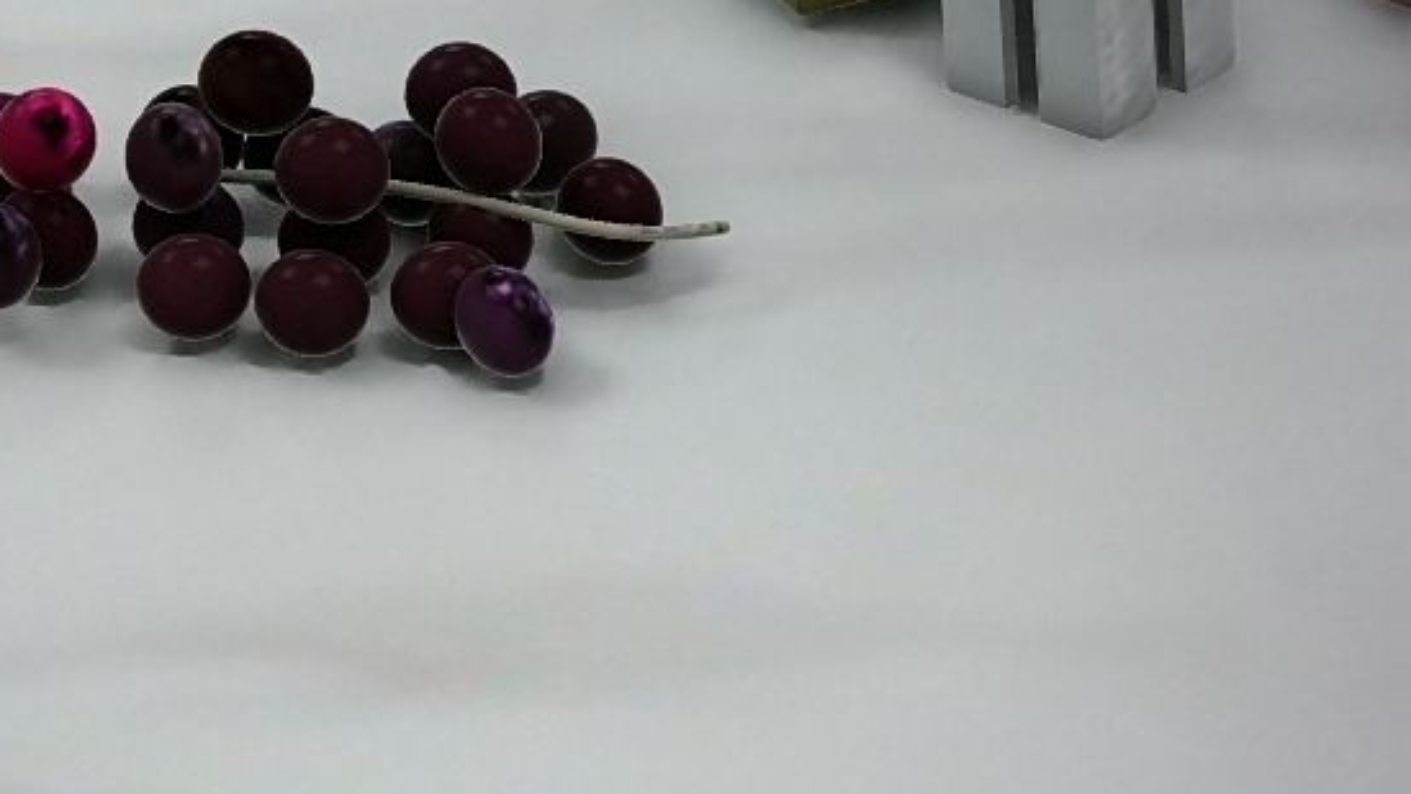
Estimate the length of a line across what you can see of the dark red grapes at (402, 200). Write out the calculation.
True span ≈ 10.7 cm
Edge pixels: (126, 173), (727, 233)
Apparent span = √((727 − 126)² + (233 − 173)²) = 604 px
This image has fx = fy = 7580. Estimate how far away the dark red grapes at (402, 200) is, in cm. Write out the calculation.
Depth = focal length × true span ÷ apparent span = 7580 × 10.7 ÷ 604 = 134.3 cm
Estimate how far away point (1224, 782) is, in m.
1.20
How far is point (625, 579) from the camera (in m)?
1.27
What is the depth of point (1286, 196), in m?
1.37
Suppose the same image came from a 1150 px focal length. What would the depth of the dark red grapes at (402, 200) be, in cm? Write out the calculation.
Depth = focal length × true span ÷ apparent span = 1150 × 10.7 ÷ 604 = 20.4 cm
